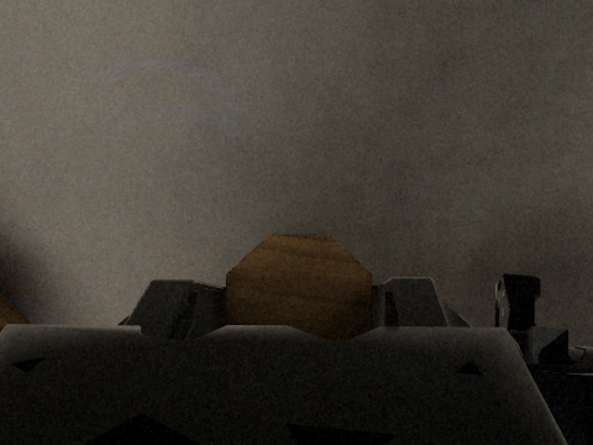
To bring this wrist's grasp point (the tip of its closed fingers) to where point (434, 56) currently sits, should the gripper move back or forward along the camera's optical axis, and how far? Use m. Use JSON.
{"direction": "forward", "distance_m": 0.109}

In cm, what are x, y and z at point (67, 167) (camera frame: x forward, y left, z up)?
(28.0, 7.3, 1.8)

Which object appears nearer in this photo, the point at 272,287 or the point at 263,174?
the point at 272,287

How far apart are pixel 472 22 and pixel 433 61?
1.6 cm

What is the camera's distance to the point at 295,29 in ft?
0.802

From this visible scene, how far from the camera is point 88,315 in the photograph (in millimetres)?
324

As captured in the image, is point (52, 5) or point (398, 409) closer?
point (398, 409)

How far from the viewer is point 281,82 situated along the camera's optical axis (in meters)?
0.256

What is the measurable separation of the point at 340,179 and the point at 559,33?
0.265 feet

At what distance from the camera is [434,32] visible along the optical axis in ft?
0.798

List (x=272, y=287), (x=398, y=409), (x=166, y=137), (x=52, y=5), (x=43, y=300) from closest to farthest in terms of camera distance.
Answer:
(x=398, y=409) → (x=272, y=287) → (x=52, y=5) → (x=166, y=137) → (x=43, y=300)

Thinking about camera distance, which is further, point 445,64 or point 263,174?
point 263,174

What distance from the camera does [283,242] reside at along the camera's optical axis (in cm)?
12.6

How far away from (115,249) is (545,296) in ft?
0.504

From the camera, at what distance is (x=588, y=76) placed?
9.85 inches

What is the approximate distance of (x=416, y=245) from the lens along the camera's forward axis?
29.6cm

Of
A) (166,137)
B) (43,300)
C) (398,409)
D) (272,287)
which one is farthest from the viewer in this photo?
(43,300)

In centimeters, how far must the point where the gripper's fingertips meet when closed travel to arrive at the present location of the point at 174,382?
9.0

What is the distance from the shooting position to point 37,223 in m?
0.296

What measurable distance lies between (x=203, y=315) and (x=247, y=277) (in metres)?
0.018

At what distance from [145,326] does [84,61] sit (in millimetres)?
176

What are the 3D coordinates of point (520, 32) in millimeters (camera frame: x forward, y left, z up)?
(242, -63, 54)

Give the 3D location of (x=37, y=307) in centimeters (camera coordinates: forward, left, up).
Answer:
(32.2, 9.5, -3.1)

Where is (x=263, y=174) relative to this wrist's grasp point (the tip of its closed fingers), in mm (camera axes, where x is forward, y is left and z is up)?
(139, 11, 28)

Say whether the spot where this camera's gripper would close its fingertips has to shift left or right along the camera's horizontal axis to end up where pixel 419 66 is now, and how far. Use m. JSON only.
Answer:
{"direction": "right", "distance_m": 0.035}

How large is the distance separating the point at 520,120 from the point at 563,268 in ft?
0.218

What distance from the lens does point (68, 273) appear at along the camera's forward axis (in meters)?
0.311
